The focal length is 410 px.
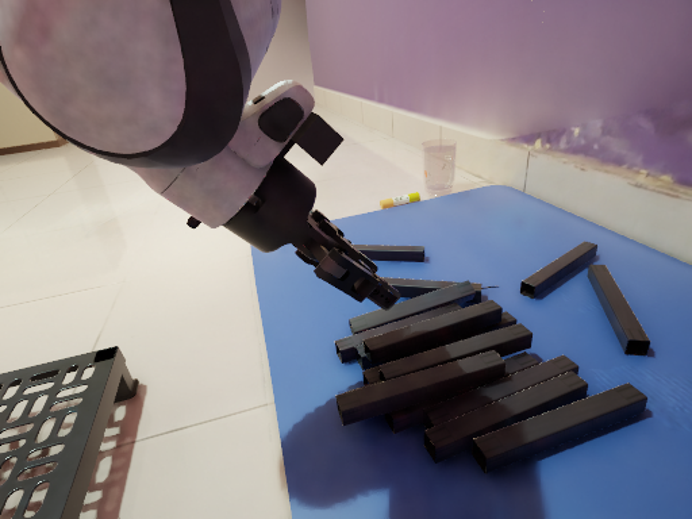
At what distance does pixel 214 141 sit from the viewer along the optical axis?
182 millimetres

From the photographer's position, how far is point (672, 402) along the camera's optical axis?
0.392 meters

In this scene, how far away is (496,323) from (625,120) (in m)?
0.435

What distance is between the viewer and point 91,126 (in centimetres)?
15.7

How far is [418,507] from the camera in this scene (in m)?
0.329

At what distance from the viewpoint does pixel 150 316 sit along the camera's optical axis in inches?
24.95

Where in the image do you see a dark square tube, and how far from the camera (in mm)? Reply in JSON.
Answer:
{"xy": [556, 273], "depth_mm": 575}

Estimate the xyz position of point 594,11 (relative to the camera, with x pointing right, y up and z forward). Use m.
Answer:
(0.404, 0.404, 0.668)

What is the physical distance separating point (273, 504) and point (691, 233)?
652 mm

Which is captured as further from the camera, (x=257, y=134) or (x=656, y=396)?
(x=656, y=396)

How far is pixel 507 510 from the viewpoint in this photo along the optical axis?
0.320 m

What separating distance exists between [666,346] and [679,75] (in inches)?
15.00

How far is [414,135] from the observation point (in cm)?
140.9

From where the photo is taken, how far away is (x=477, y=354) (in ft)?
1.364

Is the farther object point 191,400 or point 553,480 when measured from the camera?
point 191,400

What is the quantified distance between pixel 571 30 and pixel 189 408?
84.5cm

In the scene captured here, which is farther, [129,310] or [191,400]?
[129,310]

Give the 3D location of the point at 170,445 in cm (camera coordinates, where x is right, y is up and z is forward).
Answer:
(-17.7, -18.8, 41.5)
